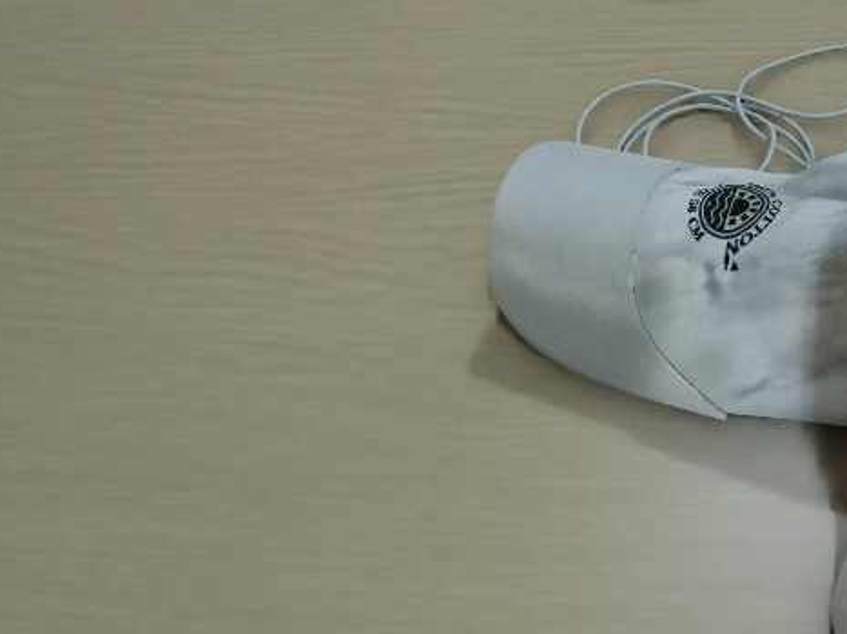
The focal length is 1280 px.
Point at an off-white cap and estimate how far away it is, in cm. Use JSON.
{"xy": [630, 230], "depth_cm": 58.5}
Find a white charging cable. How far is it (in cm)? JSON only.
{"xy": [809, 154], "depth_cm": 71.6}
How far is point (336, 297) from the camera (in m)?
0.664
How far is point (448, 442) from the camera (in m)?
0.594
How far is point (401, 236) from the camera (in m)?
0.693
